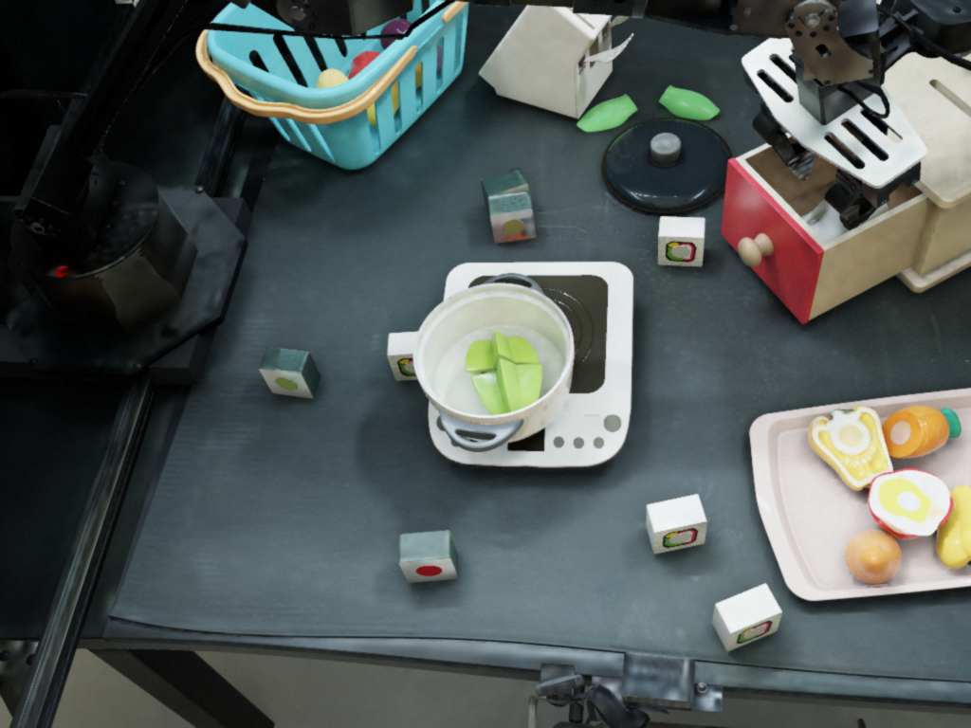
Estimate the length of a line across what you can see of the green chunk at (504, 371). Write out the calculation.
Real size ≈ 5.3 cm
Edges: (474, 386), (537, 355)
Size in the image = √((537 - 474)² + (386 - 355)²) = 70 px
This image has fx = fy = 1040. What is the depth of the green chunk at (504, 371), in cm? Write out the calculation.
Depth = focal length × real size / size in the image = 1040 × 5.3 / 70 = 78.7 cm
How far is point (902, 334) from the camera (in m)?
0.815
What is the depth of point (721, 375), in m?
0.815
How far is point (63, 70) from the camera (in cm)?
106.0
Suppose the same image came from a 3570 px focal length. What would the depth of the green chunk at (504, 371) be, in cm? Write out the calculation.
Depth = focal length × real size / size in the image = 3570 × 5.3 / 70 = 270.3 cm
